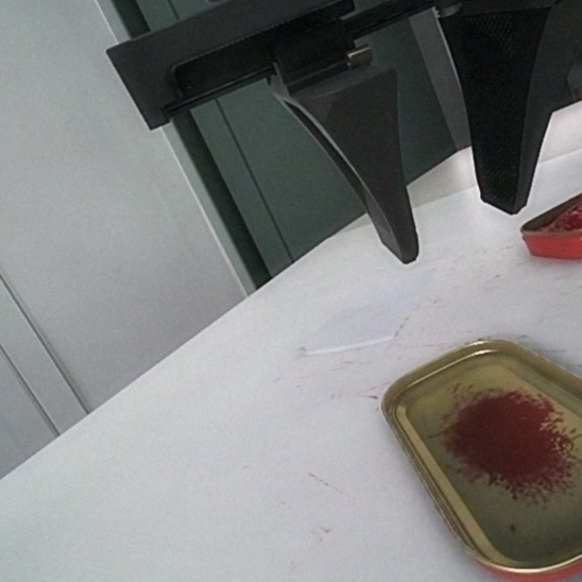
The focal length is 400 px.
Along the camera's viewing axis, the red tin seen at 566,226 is 34.6 cm out.
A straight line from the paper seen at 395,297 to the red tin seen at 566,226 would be 17.0 cm long.
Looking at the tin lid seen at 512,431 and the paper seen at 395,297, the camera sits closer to the tin lid.
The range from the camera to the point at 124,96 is 111.9 cm.
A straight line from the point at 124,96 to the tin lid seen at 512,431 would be 125.0 cm long.
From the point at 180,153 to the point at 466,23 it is 120.7 cm.
